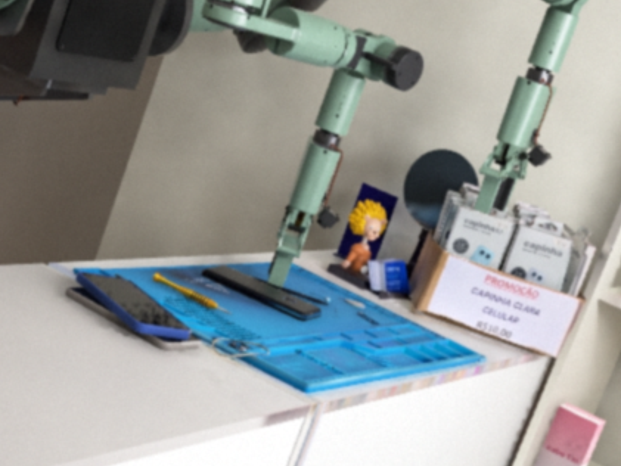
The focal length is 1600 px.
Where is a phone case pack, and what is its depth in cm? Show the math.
Position in the image: (486, 233)
Opposite edges: (452, 222), (505, 242)
Apparent span = √((505 - 452)² + (242 - 222)²) = 57 px
Actual span ≈ 8.5 cm
Distance = focal length × actual span / apparent span = 1600 × 8.5 / 57 = 238.6 cm
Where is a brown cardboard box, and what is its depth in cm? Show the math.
Position in the image: (534, 323)
Opposite edges: (414, 266), (570, 331)
Apparent span = √((570 - 414)² + (331 - 266)²) = 169 px
Actual span ≈ 26.3 cm
Distance = focal length × actual span / apparent span = 1600 × 26.3 / 169 = 249.0 cm
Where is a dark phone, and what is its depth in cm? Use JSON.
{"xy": [93, 304], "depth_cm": 184.4}
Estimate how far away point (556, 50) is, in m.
2.221
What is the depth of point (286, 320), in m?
2.115
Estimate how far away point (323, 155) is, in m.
2.171
